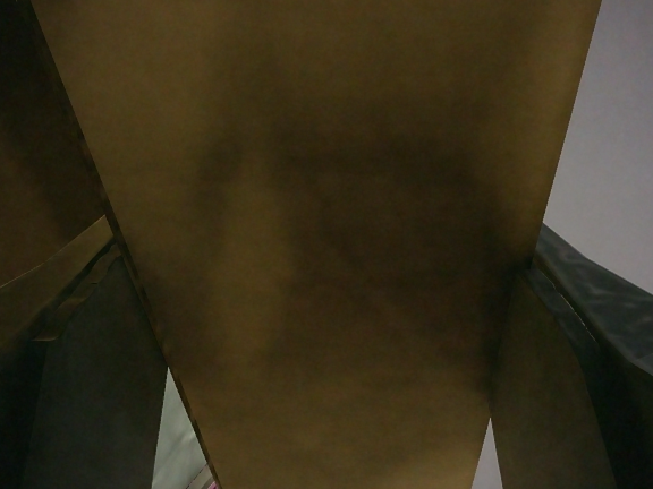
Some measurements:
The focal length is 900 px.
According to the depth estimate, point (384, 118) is 0.09 m from the camera.
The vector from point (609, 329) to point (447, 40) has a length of 0.03 m.
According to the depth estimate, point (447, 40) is 0.08 m from the camera.
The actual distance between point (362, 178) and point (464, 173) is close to 0.01 m.
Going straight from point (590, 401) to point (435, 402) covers 0.06 m.
